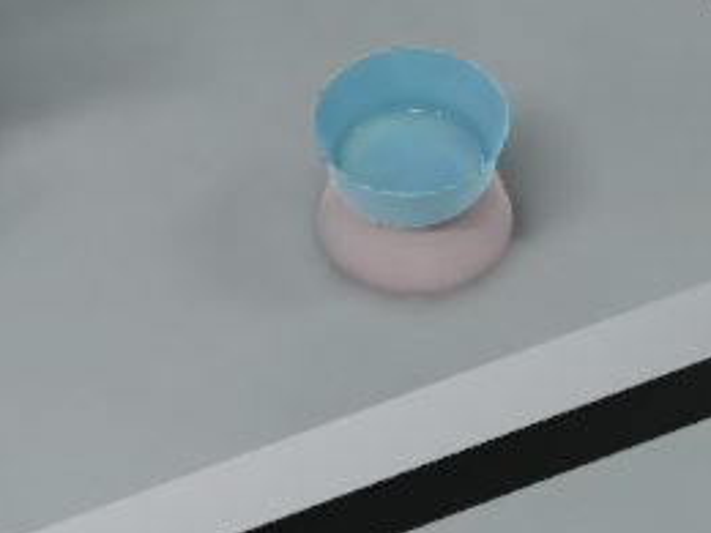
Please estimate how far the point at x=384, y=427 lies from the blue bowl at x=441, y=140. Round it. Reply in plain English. A string stretched from the point at x=384, y=427 to the blue bowl at x=441, y=140 would measure 6 ft.
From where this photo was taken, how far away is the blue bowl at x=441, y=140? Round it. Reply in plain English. Seen from the camera, the blue bowl at x=441, y=140 lies at a depth of 12 ft.
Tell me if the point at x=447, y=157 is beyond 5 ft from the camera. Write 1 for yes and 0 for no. 1
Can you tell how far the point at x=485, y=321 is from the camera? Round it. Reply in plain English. The distance between the lens and the point at x=485, y=321 is 12 ft.
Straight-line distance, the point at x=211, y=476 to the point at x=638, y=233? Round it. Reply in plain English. The distance separating the point at x=211, y=476 and the point at x=638, y=233 is roughly 6 ft.
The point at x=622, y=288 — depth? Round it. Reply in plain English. Looking through the camera, the point at x=622, y=288 is about 12 ft away.
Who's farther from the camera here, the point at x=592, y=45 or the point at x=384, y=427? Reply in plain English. Comparing how far the point at x=592, y=45 and the point at x=384, y=427 are from the camera, the farther is the point at x=592, y=45.
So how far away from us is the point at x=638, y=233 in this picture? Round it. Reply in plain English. The distance between the lens and the point at x=638, y=233 is 12 ft.
